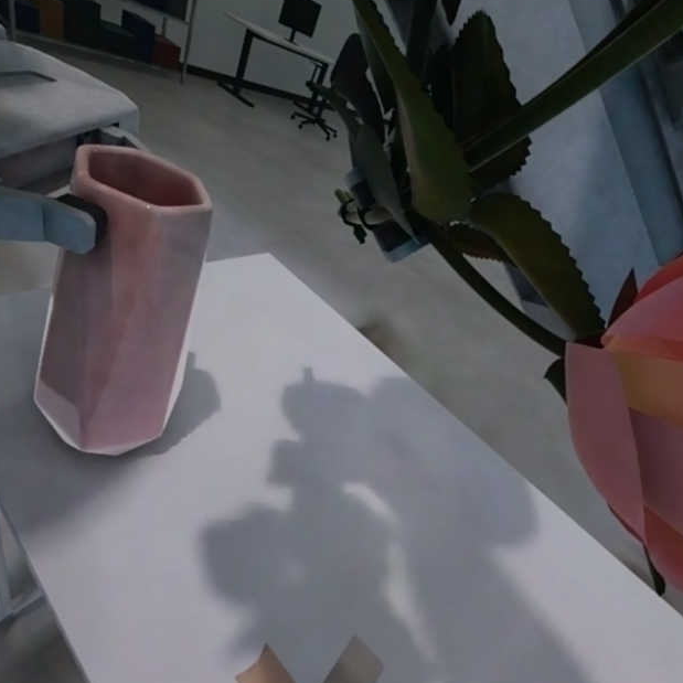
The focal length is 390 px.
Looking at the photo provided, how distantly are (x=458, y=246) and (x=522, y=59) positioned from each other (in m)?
0.06

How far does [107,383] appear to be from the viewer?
0.708 feet

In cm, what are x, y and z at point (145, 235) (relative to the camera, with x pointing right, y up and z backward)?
(-9.0, 4.8, -17.1)

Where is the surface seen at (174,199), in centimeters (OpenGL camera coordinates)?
(-9.7, 8.3, -21.8)

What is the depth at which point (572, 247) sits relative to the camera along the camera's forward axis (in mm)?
147

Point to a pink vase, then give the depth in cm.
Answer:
(114, 354), 20.4 cm

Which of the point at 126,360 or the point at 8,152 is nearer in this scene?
the point at 8,152

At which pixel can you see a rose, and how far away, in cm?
[654, 451], 5.4 cm

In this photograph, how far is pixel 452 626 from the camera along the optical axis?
0.977 ft

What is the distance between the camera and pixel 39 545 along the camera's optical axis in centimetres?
22.4

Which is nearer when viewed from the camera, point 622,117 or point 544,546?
point 622,117

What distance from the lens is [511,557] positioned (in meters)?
0.37

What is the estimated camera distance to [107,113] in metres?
0.22

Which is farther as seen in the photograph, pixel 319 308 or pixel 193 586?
pixel 319 308

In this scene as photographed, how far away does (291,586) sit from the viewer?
0.27 metres

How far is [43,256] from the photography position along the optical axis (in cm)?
140.4

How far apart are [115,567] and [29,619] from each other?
782 millimetres

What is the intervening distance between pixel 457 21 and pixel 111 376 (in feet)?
0.74

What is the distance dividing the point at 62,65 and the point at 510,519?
1.685ft
